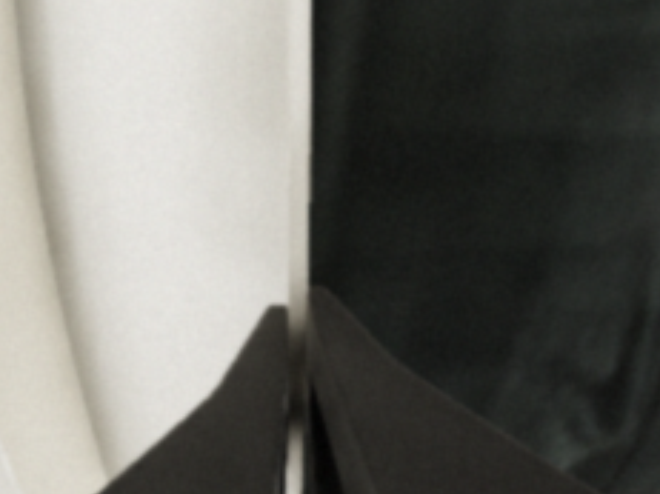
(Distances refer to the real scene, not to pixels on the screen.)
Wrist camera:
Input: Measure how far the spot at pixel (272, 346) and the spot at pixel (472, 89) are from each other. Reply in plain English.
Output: My estimate is 0.06 meters.
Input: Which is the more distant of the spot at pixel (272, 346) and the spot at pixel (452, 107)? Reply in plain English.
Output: That would be the spot at pixel (452, 107).
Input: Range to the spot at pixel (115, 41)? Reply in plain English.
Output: 0.10 meters.
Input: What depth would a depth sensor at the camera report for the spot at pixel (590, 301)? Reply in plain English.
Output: Roughly 0.13 meters from the viewpoint.
